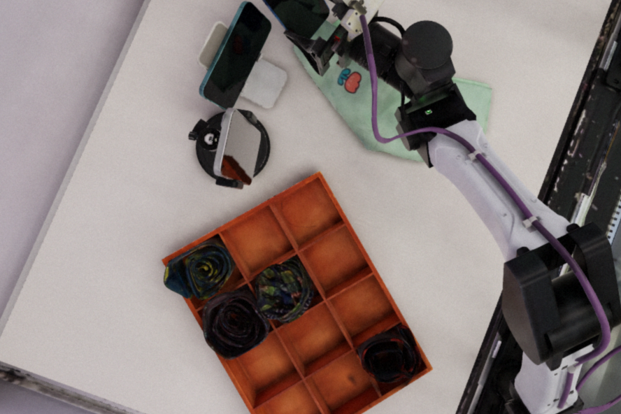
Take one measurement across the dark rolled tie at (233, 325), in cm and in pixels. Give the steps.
Physical size ≈ 9.5 cm
Edge pixels: (216, 295), (248, 351)
Size in pixels = √((248 − 216)² + (351 − 295)²) = 64 px
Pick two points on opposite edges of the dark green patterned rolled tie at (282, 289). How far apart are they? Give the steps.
Physical size ≈ 8.9 cm
Edge pixels: (271, 265), (297, 318)
Size in pixels = √((297 − 271)² + (318 − 265)²) = 59 px
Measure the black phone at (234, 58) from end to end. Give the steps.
Physical size ≈ 14.7 cm
Edge pixels: (213, 103), (259, 9)
Size in pixels = √((259 − 213)² + (103 − 9)²) = 105 px
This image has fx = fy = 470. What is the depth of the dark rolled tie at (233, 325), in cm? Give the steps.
Depth = focal length × physical size ÷ size in pixels = 470 × 9.5 ÷ 64 = 69.8 cm
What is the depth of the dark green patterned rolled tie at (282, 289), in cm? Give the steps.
Depth = focal length × physical size ÷ size in pixels = 470 × 8.9 ÷ 59 = 70.9 cm
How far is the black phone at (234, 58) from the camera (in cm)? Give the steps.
Depth = focal length × physical size ÷ size in pixels = 470 × 14.7 ÷ 105 = 65.8 cm
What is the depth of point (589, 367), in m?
0.78
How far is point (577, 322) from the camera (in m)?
0.43
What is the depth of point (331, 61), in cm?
73.3
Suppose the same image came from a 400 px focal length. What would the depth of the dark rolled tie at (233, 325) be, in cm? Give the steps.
Depth = focal length × physical size ÷ size in pixels = 400 × 9.5 ÷ 64 = 59.4 cm
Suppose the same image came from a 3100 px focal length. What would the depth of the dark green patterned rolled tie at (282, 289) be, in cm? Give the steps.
Depth = focal length × physical size ÷ size in pixels = 3100 × 8.9 ÷ 59 = 467.6 cm
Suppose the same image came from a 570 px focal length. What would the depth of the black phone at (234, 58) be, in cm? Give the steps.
Depth = focal length × physical size ÷ size in pixels = 570 × 14.7 ÷ 105 = 79.8 cm
